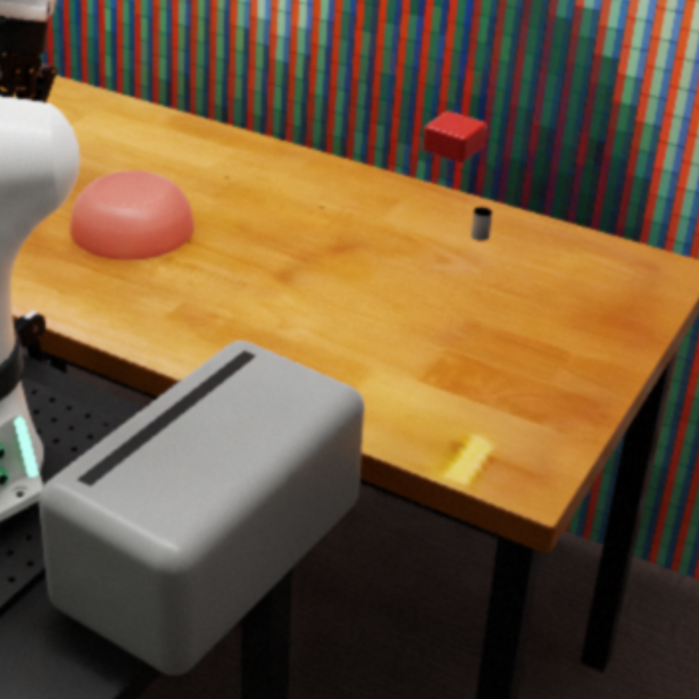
How far back from the lens is the pink bowl near (149, 208) in meters? Round it. Digits only.
1.7
How far back from the lens is the spot at pixel (76, 373) in meters? Round it. Digits only.
2.8
How far back from the lens is the spot at pixel (379, 494) in meters? Round it. Digits only.
2.5
How far back from the lens is the spot at pixel (341, 688) in meters? Round it. Digits only.
2.1
